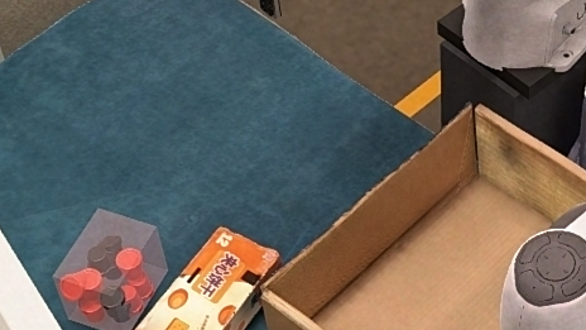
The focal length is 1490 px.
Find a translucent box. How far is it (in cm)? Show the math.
Pixel: (120, 286)
Edge pixels: (79, 323), (142, 221)
Size in pixels = sqrt((142 - 79)**2 + (323 - 221)**2) = 120 px
True size ~ 14.2 cm
Depth = focal length * true size / size in pixels = 1490 * 14.2 / 120 = 176.3 cm
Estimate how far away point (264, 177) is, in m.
1.867
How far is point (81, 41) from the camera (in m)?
2.033
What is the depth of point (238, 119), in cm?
192.8
